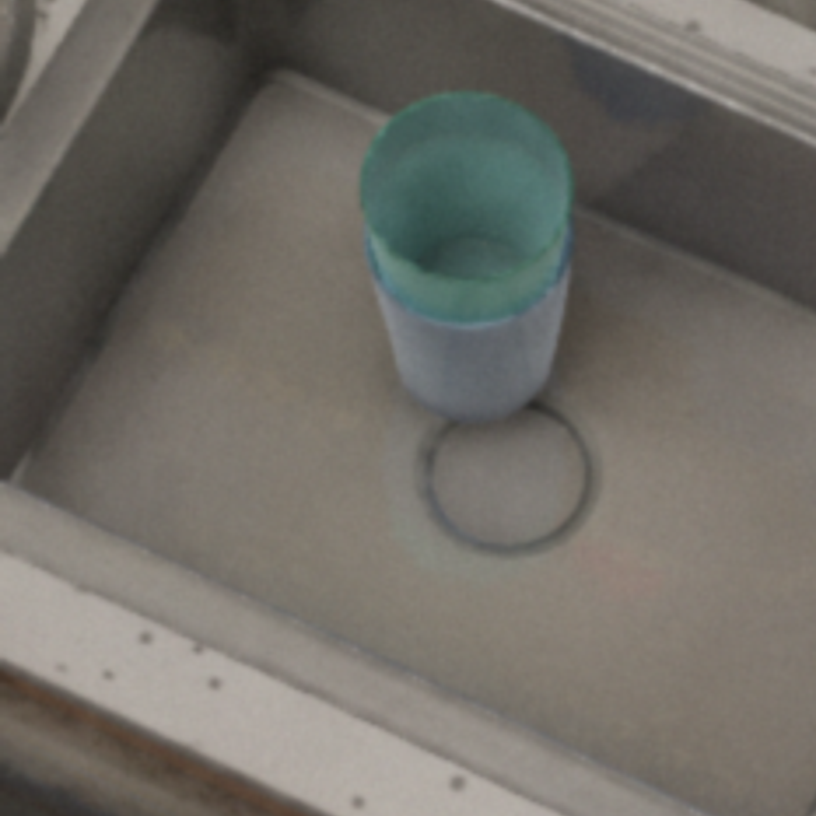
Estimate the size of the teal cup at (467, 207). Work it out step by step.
Actual size ≈ 5.3 cm
Opposite edges: (467, 91), (467, 324)
Apparent size = 324 − 91 = 233 px
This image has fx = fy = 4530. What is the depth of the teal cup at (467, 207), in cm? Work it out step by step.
Distance from the camera = focal length × actual size / apparent size = 4530 × 5.3 / 233 = 103.0 cm
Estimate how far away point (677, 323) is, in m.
1.111
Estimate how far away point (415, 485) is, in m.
1.091
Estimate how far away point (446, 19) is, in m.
1.077
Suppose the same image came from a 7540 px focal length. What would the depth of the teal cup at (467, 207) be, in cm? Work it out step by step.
Distance from the camera = focal length × actual size / apparent size = 7540 × 5.3 / 233 = 171.5 cm
